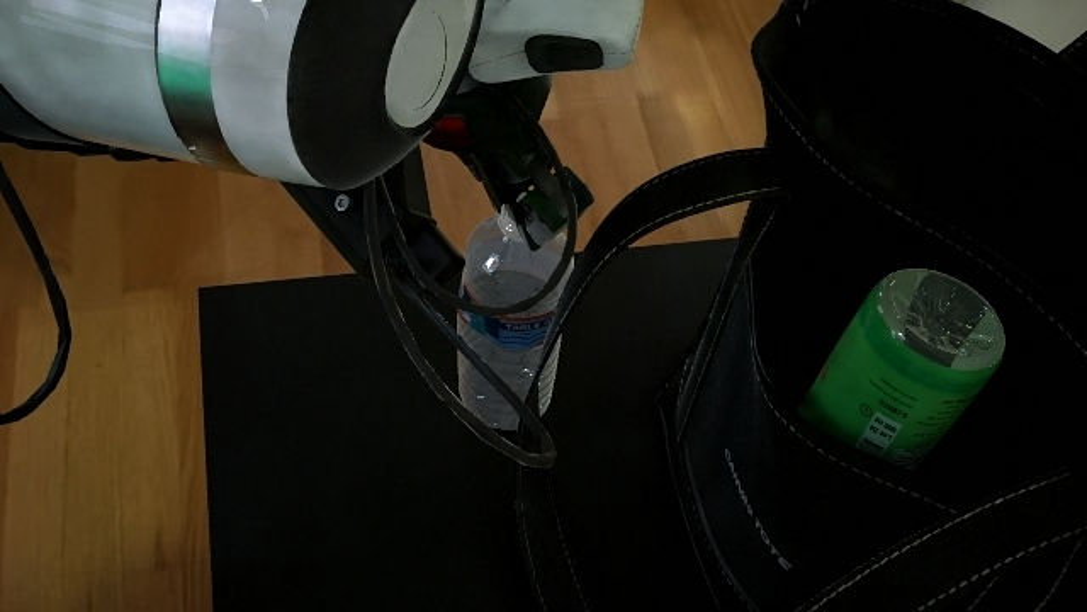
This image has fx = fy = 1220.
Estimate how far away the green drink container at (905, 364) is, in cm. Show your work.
Real span ≈ 6.5 cm
Opposite edges: (847, 326), (967, 406)
Span in the image = sqrt((967 - 847)^2 + (406 - 326)^2) = 144 px
Depth = focal length * real span / span in the image = 1220 * 6.5 / 144 = 55.1 cm
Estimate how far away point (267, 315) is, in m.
0.87
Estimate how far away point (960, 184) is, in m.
0.73
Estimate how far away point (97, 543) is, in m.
1.23
